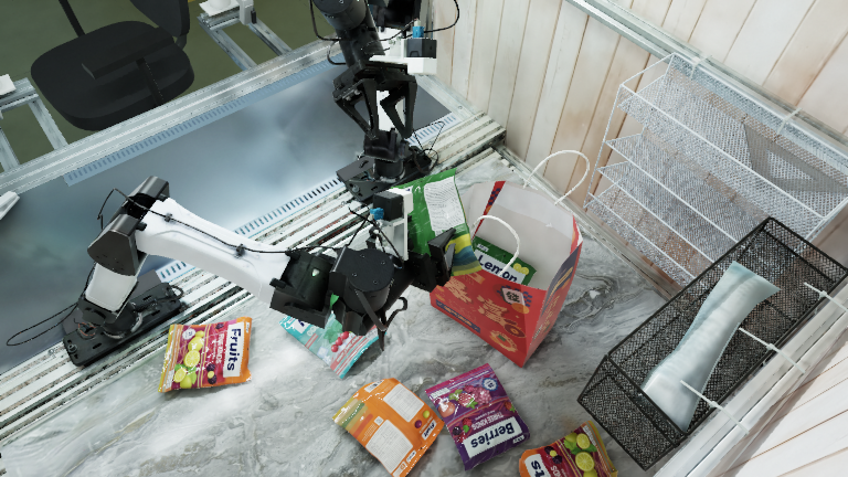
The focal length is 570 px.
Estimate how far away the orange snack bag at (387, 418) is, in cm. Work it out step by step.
Real size ≈ 15.2 cm
Endpoints: (357, 390), (423, 453)
Apparent size = √((423 - 357)² + (453 - 390)²) = 91 px
Depth = focal length × real size / apparent size = 570 × 15.2 / 91 = 95.2 cm
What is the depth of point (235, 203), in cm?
124.3
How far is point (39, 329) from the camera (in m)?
1.055
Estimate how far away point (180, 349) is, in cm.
100.9
